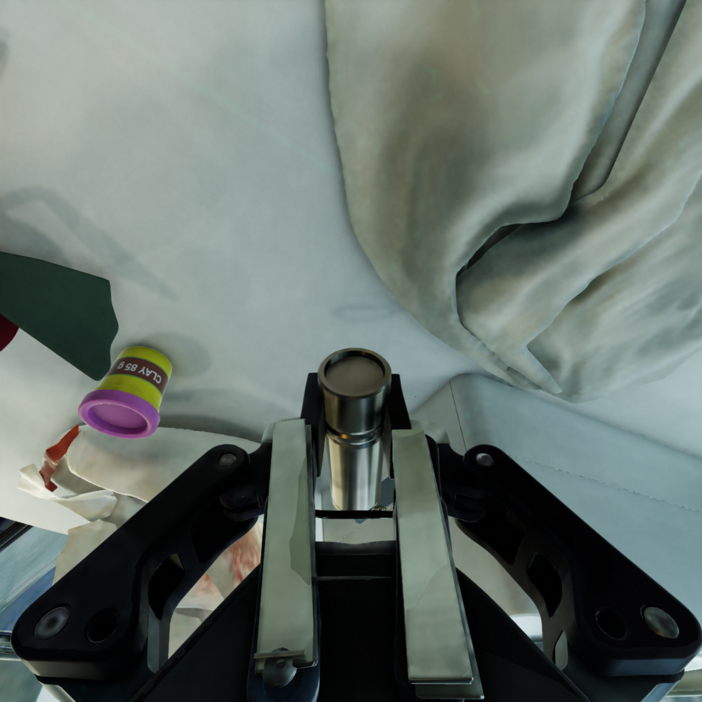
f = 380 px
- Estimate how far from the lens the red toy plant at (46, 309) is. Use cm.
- ~20.4 cm
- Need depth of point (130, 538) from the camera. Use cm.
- ~8.9 cm
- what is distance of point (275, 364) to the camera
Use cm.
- ~30.6 cm
